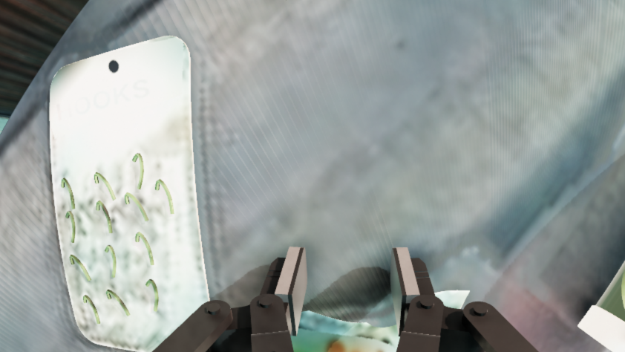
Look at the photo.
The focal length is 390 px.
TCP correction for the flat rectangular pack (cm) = 10.9 to the left, then 2.6 up
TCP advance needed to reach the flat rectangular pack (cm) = 1.6
